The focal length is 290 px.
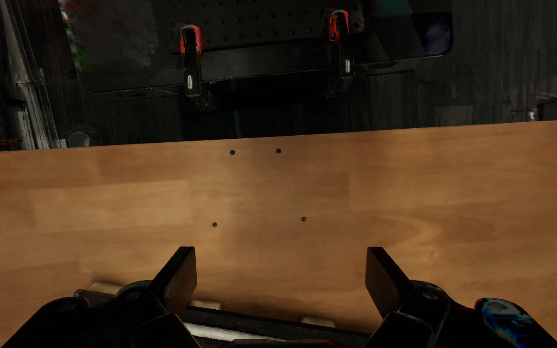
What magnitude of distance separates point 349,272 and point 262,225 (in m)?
0.186

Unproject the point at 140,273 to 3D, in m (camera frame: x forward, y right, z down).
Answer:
(0.519, -0.247, 0.179)

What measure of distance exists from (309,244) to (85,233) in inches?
15.58

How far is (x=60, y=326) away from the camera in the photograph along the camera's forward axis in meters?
0.083

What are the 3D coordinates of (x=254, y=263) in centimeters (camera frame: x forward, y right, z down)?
(52.9, -4.4, 16.4)

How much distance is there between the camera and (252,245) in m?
0.525

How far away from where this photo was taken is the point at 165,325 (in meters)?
0.078

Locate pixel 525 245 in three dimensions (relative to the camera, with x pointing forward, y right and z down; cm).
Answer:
(55.3, 47.2, 13.6)

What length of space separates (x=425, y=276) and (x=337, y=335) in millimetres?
204

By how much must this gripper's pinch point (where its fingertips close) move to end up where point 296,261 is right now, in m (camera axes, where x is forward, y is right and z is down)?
(0.376, 0.032, 0.119)

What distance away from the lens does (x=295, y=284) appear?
21.13 inches

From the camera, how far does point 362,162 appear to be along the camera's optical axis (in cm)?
52.0

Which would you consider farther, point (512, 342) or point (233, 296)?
point (233, 296)

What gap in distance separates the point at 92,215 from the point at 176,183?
0.155 metres

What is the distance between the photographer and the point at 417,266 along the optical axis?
546 millimetres

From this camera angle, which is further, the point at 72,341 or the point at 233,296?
the point at 233,296

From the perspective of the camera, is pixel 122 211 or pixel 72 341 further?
pixel 122 211

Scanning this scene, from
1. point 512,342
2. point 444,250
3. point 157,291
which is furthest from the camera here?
point 444,250

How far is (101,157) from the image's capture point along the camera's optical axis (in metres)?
0.495

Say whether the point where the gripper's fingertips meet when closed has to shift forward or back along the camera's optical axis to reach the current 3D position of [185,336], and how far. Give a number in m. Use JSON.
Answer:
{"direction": "back", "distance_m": 0.083}

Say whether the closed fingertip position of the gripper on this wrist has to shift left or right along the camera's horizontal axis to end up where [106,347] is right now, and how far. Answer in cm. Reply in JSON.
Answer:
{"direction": "left", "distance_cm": 5.8}

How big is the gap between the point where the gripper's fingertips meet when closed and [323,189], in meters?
0.373

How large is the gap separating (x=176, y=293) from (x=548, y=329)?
2.560ft

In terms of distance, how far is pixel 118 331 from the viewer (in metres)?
0.092

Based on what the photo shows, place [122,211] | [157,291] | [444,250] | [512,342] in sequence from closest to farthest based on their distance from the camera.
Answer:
1. [512,342]
2. [157,291]
3. [122,211]
4. [444,250]

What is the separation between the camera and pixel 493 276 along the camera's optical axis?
55.6 cm

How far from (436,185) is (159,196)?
499 mm
